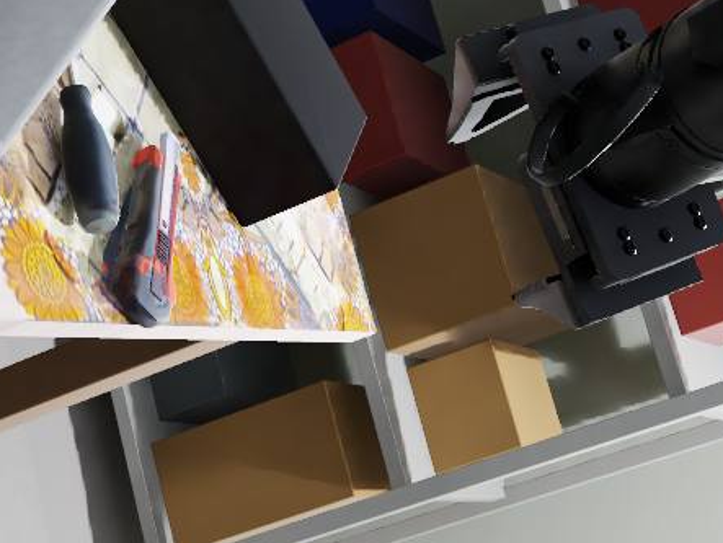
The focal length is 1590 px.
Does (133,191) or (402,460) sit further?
(402,460)

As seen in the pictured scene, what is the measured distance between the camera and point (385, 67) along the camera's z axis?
96.28 inches

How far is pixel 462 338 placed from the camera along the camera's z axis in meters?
2.40

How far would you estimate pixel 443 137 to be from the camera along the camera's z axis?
2.58 m

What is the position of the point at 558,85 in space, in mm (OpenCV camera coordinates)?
(76, -71, 612)

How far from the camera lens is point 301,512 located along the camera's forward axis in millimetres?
2364

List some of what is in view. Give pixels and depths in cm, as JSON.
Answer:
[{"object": "black box", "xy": [230, 12], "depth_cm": 110.1}, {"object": "utility knife", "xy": [139, 287], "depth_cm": 98.5}, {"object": "long screwdriver", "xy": [80, 154], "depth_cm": 97.4}]

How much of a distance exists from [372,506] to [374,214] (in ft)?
1.44

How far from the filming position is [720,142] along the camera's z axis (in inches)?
21.73

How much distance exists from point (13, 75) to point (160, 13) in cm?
67.9

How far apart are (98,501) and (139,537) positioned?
0.11 metres

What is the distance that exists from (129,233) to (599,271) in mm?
483

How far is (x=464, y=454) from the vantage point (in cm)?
234.1

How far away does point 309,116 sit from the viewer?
1152 millimetres

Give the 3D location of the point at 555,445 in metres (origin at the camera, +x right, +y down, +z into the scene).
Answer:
(0.262, 0.236, 2.154)

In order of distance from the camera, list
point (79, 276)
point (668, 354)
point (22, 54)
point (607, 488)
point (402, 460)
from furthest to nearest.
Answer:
point (607, 488) → point (402, 460) → point (668, 354) → point (79, 276) → point (22, 54)

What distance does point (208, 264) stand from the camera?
112.1 cm

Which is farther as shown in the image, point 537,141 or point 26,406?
point 26,406
